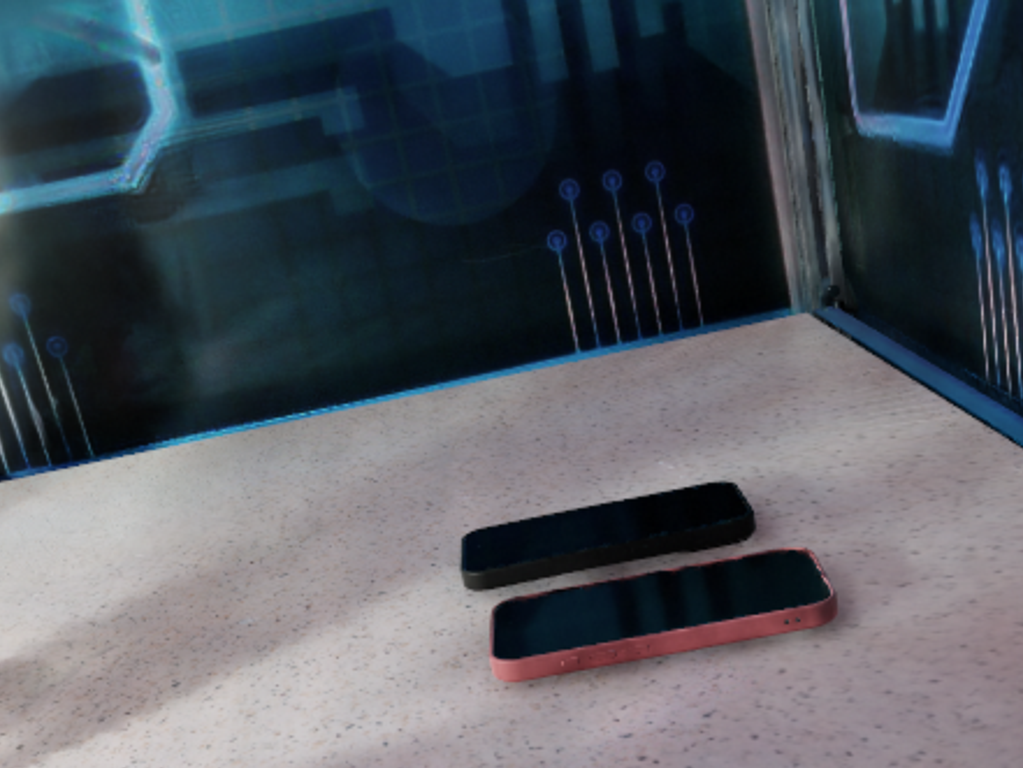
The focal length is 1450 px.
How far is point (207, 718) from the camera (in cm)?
64.2
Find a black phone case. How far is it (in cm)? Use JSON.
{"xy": [509, 578], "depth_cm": 71.8}
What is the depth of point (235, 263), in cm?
120.4
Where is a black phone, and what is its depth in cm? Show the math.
Position in the image: (762, 576)
Endpoints: (494, 634), (820, 573)
Apparent size = √((820 − 494)² + (634 − 573)²) = 332 px
Physical size ≈ 14.5 cm
Depth = focal length × physical size / apparent size = 1450 × 14.5 / 332 = 63.3 cm
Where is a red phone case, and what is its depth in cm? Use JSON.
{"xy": [632, 653], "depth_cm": 60.6}
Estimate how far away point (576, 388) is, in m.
1.093
